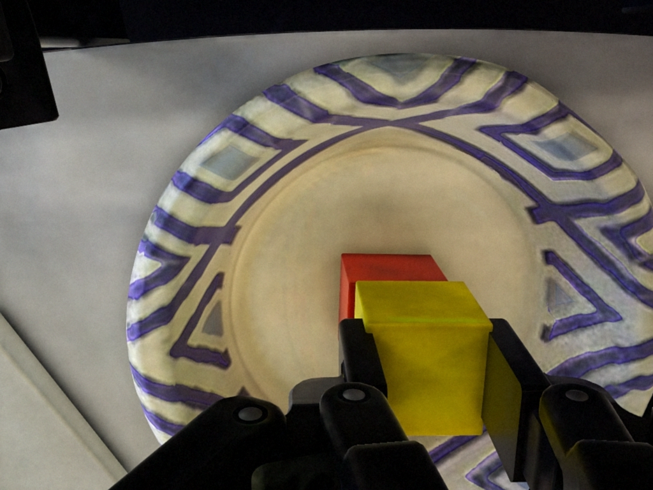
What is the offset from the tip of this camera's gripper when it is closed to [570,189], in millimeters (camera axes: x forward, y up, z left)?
(24, 42, -46)

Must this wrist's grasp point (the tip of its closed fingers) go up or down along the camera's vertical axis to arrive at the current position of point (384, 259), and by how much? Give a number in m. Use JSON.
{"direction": "up", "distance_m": 0.022}

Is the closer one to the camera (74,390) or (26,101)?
(26,101)

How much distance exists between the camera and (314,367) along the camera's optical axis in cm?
23.2

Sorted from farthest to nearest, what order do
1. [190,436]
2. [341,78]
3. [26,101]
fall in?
[341,78] → [26,101] → [190,436]

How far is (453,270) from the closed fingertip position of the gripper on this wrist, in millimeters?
58

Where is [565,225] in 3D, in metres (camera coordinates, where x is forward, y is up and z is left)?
(0.209, 0.006, -0.071)

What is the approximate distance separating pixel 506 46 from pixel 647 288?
81mm

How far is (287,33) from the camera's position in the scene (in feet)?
0.68

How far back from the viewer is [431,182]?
0.714 ft

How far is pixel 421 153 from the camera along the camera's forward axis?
0.21m

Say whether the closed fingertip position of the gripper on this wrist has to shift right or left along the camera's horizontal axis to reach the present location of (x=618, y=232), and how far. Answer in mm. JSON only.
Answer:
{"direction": "right", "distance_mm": 57}

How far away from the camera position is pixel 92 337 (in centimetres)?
22.9

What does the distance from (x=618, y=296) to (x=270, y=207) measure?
104 mm

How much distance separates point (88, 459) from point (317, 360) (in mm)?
81

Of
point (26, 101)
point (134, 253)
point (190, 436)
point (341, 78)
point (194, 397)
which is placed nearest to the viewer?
point (190, 436)

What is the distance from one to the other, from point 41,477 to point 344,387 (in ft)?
0.49

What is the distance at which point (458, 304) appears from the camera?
0.562ft

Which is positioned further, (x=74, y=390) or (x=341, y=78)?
(x=74, y=390)

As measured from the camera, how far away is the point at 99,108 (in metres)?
0.21

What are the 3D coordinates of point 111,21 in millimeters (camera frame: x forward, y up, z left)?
(248, 79, 75)

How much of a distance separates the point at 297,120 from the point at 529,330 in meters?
0.11

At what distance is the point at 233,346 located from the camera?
22.1cm

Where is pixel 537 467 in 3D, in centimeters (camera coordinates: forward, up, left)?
(13.1, -4.1, -3.9)

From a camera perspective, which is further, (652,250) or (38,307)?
(38,307)

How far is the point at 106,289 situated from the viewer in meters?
0.22

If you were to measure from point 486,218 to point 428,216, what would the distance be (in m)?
0.02
